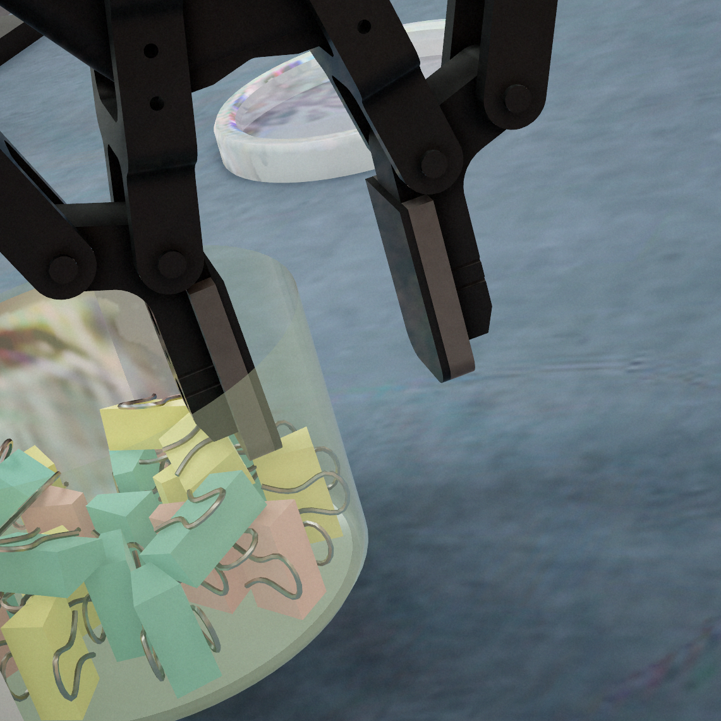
Question: Checking: how far is the point at 298,170 from my camera right now? Reply in plain English.
Answer: I'd estimate 22.6 in.

Question: please estimate depth for the point at 10,38
Reply in plain English.
Answer: It's 31.5 in away.

Question: does the point at 488,54 sit closer to the lens than the point at 227,103 does
True or false?
Answer: true

Question: At what distance from the camera does the point at 24,249 appear? Reply in plain English.
Answer: Somewhere near 13.1 in.

Question: How far into the scene is the point at 455,108, counting from the camera? Reply in plain English.
Answer: Close to 13.8 in.

Question: Using depth, how far is the point at 488,54 from the point at 24,249? Reply in plain English.
Answer: Just about 3.5 in.

